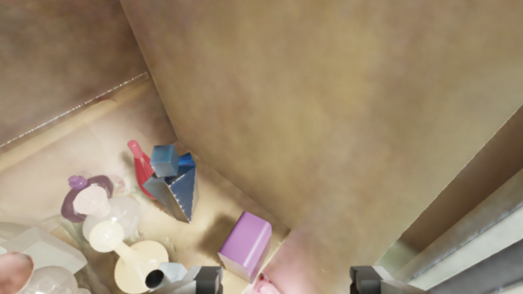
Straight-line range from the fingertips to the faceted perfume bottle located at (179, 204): 31.3 cm.
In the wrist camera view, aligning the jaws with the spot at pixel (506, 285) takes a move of 15.9 cm to the right and 3.2 cm down.
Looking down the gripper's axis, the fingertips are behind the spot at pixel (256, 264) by 24.3 cm.
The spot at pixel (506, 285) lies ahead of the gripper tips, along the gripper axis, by 6.1 cm.
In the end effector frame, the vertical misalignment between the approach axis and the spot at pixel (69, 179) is 2.0 cm up.
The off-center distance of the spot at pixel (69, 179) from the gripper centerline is 33.0 cm to the left.
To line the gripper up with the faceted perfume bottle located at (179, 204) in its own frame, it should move 15.0 cm to the left and 1.7 cm down.
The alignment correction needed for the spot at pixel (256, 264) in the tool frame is 3.2 cm to the left and 9.3 cm down.
